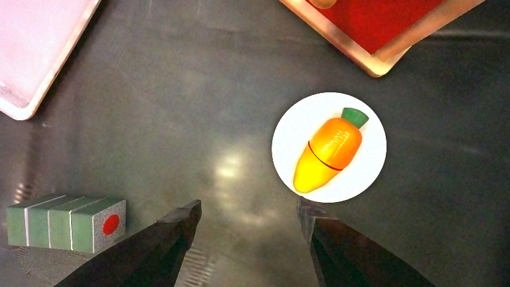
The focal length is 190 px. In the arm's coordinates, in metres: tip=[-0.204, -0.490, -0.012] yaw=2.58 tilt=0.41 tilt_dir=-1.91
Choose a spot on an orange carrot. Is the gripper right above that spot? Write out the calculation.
Orange carrot: pixel (330, 143)
Going straight down, the gripper lands at: (256, 180)
Gap right in the image ≈ 0.059 m
Gap up in the image ≈ 0.040 m
Image right, in the arm's axes = (cos(yaw), sin(yaw)) = (cos(2.58), sin(2.58)) = (-0.846, 0.533)
Image up, in the arm's axes = (-sin(yaw), cos(yaw)) = (-0.533, -0.846)
Move = gap right × image right + gap up × image up = 0.059 × (-0.846, 0.533) + 0.040 × (-0.533, -0.846) = (-0.071, -0.002) m
Goal = tip + move = (-0.204, -0.490) + (-0.071, -0.002) = (-0.275, -0.492) m
Distance to move = √((-0.071)² + (-0.002)²) = 0.071 m
Lined up (within 0.02 m)? 0.071 ≥ 0.02, so no
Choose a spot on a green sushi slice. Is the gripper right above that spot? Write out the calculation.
Green sushi slice: pixel (64, 219)
Going straight down, the gripper lands at: (256, 180)
Gap right in the image ≈ -0.169 m
Gap up in the image ≈ -0.031 m
Image right, in the arm's axes = (cos(yaw), sin(yaw)) = (cos(2.58), sin(2.58)) = (-0.846, 0.533)
Image up, in the arm's axes = (-sin(yaw), cos(yaw)) = (-0.533, -0.846)
Move = gap right × image right + gap up × image up = -0.169 × (-0.846, 0.533) + (-0.031) × (-0.533, -0.846) = (0.159, -0.064) m
Goal = tip + move = (-0.204, -0.490) + (0.159, -0.064) = (-0.045, -0.554) m
Distance to move = √(0.159² + (-0.064)²) = 0.171 m
Lined up (within 0.02 m)? 0.171 ≥ 0.02, so no
